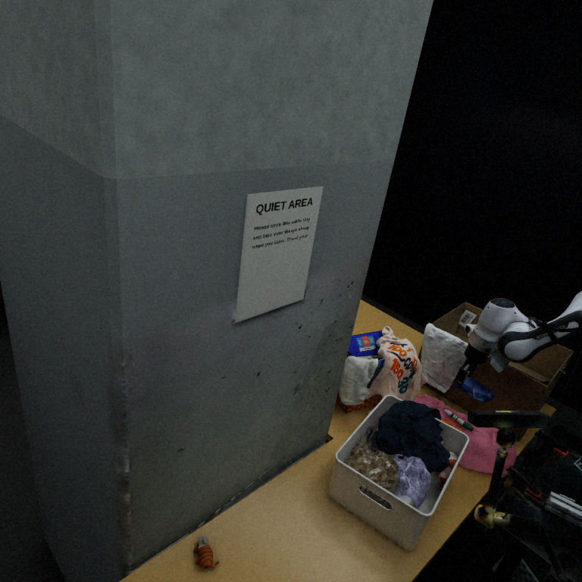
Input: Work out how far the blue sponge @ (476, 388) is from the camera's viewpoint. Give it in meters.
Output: Around 1.56 meters
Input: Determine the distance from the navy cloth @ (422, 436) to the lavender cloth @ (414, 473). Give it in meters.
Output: Around 0.12 meters
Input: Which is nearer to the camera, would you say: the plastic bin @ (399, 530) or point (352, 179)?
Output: Point (352, 179)
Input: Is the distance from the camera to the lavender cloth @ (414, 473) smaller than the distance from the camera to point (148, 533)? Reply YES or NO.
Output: NO
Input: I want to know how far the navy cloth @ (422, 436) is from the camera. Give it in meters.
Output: Around 1.39 meters
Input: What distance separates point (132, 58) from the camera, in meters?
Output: Around 0.60 meters
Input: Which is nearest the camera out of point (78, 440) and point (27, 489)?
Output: Point (78, 440)
